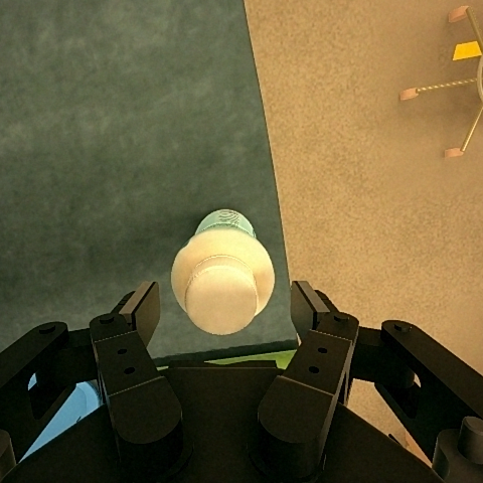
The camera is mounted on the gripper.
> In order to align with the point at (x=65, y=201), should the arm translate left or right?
left
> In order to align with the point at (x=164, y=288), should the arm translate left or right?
left
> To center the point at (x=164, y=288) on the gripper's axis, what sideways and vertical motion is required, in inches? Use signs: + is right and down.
(-2.8, 2.6)
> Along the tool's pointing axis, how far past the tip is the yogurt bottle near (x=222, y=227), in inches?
1.4
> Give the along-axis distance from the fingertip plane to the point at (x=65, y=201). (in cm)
17.0
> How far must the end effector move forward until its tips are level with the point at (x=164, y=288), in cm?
16.8
